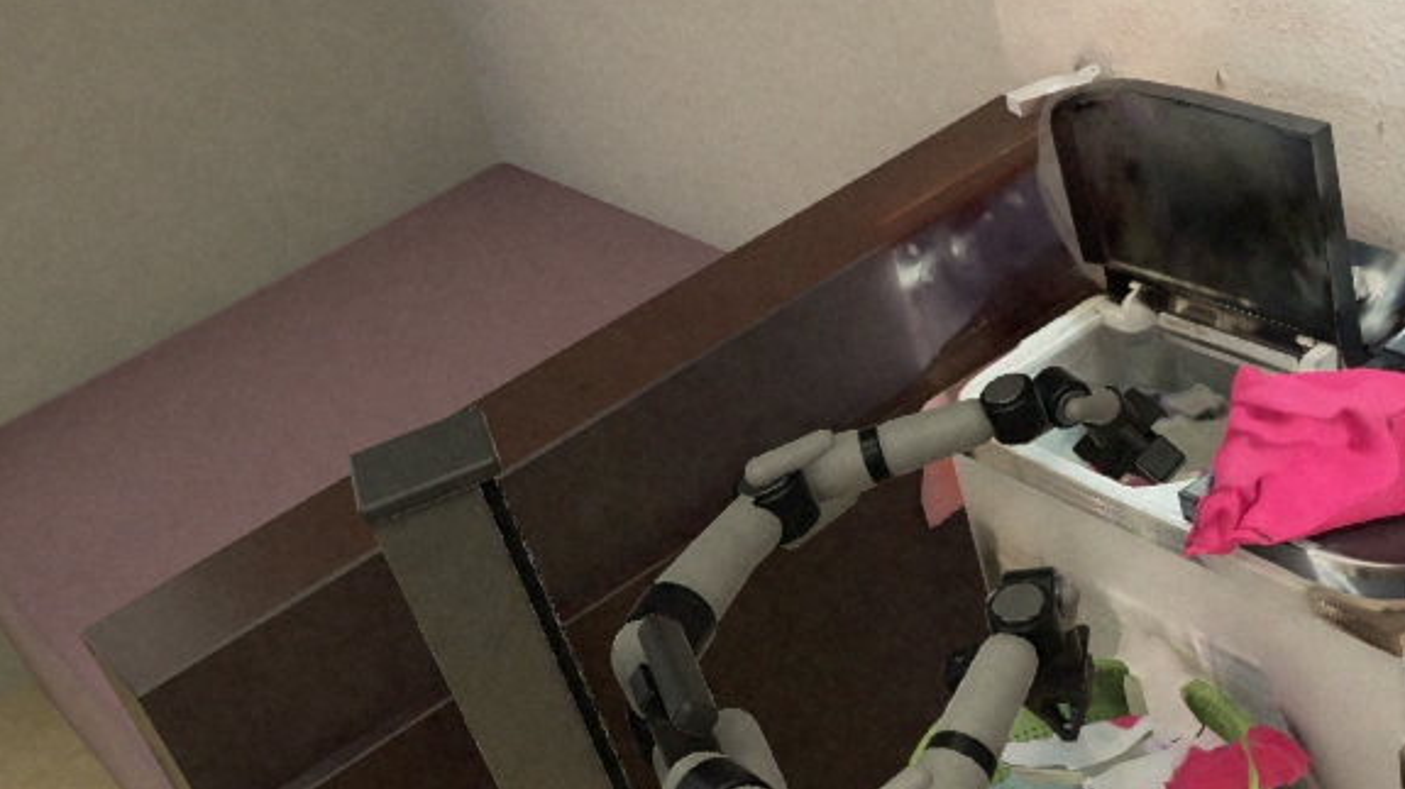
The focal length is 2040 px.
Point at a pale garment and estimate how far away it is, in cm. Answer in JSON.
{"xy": [1171, 721], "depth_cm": 231.1}
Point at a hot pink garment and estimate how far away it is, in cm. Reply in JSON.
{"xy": [1266, 458], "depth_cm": 204.0}
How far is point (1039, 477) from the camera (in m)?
2.316
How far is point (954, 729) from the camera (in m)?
1.750
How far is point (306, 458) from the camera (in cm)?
341.4
